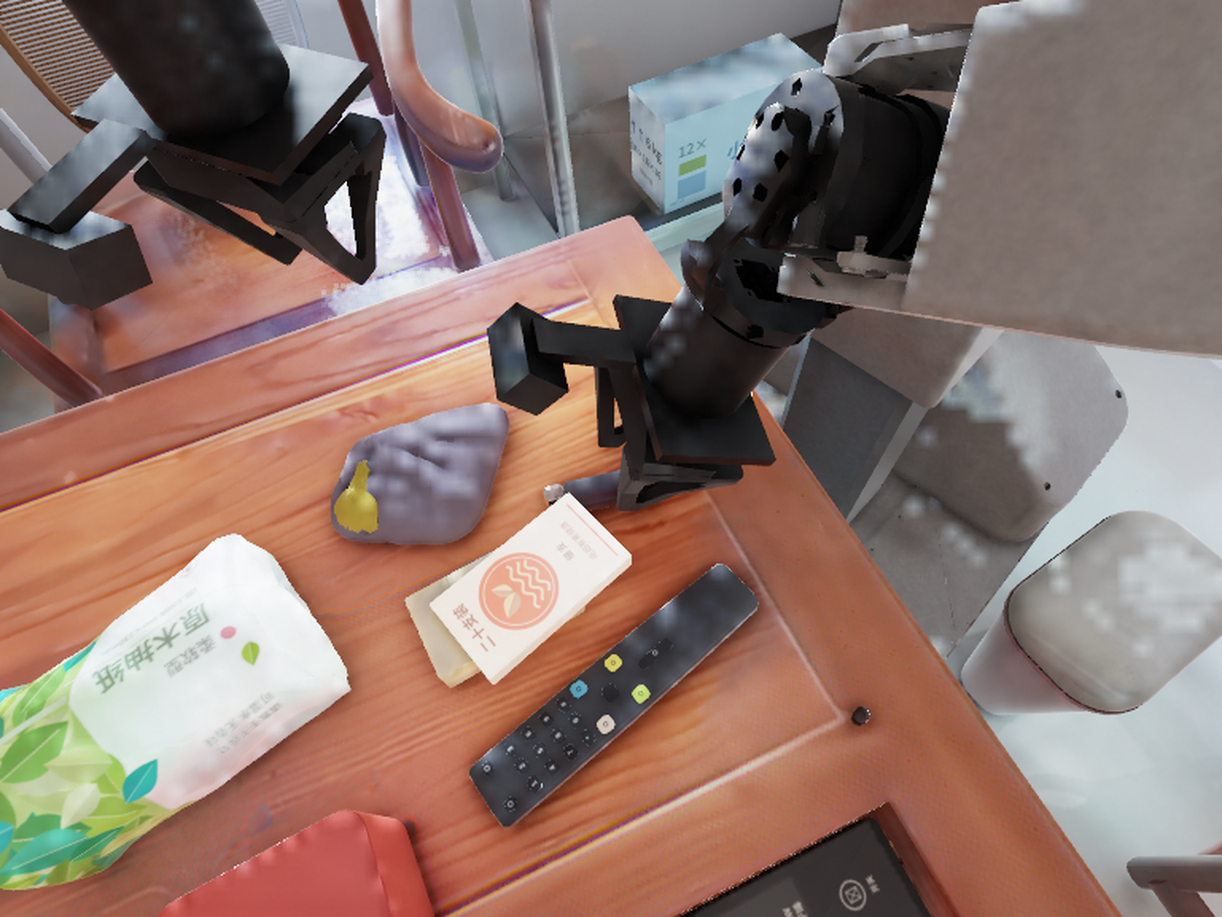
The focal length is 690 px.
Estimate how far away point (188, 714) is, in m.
0.323
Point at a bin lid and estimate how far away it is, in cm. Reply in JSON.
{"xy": [1155, 597], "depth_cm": 80.2}
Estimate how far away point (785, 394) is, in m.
1.033
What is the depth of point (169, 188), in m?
0.297
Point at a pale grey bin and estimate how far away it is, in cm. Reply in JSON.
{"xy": [1003, 672], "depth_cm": 89.4}
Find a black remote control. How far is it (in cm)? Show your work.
Location: (608, 699)
Edges: (485, 802), (742, 581)
Size in the image = sqrt((742 - 485)^2 + (802 - 581)^2) = 339 px
True size: about 17.8 cm
Distance = focal length * true size / size in the image = 690 * 17.8 / 339 = 36.2 cm
